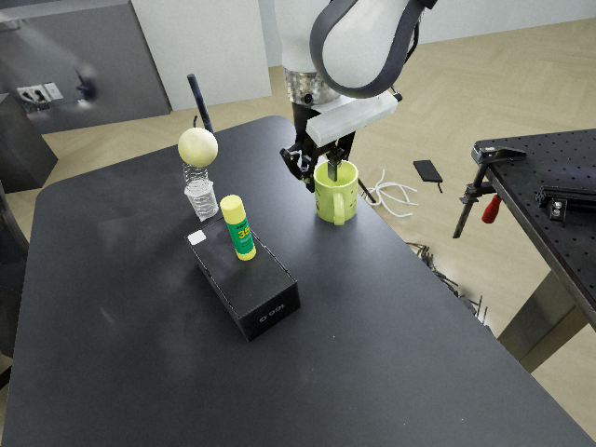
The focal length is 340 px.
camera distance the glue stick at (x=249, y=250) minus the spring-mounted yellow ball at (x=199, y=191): -15.9 cm
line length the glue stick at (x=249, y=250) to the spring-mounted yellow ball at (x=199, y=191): 22.8 cm
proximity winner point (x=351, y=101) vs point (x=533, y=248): point (x=351, y=101)
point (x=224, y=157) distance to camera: 87.6 cm
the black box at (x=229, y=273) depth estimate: 52.3 cm
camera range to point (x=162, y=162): 88.6 cm
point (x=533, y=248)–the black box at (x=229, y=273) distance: 149.1 cm
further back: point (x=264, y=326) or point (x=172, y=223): point (x=172, y=223)
